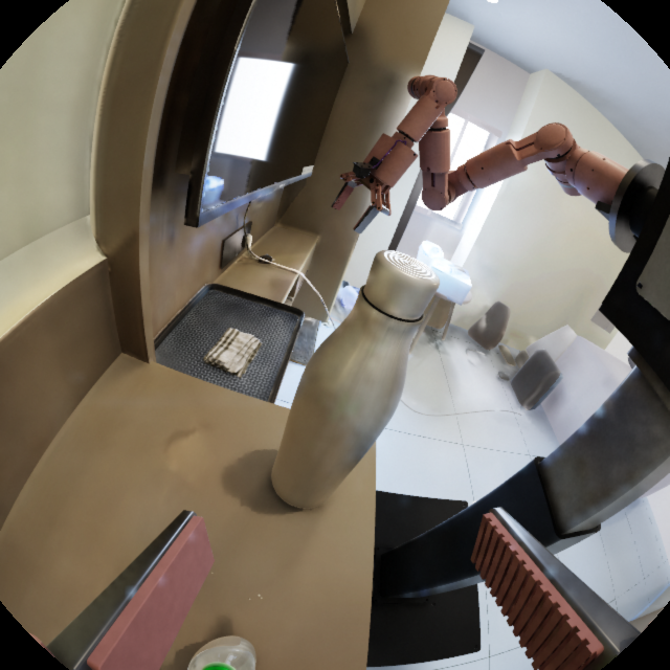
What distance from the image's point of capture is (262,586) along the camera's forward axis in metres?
0.238

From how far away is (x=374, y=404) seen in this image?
21.1 centimetres

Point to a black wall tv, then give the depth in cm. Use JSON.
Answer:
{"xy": [253, 51], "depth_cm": 26.2}

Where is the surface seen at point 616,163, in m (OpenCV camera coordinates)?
(0.457, -0.278, 0.261)

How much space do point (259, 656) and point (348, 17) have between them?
1.578 metres

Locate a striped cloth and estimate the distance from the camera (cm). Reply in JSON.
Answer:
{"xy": [235, 343], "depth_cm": 61.1}

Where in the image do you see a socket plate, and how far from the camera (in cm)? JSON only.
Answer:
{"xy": [236, 238], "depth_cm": 84.2}

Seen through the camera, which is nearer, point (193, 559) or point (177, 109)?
point (193, 559)

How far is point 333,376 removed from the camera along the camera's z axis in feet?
0.692

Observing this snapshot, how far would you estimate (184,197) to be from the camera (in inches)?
18.71

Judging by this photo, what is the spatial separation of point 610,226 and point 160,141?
2.272 feet

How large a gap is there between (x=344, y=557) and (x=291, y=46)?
810 millimetres

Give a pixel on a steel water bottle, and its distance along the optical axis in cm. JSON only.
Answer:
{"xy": [327, 442], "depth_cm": 23.4}

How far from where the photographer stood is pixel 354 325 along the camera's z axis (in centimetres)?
20.2

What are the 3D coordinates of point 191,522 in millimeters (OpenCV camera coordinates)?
(-40, 53, 64)

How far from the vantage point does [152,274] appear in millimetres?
464

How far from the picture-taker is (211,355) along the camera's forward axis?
0.549 meters

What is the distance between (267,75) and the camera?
13.44 inches

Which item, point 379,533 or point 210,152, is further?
point 379,533

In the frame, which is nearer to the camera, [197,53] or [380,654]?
[197,53]

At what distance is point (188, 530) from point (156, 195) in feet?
1.633
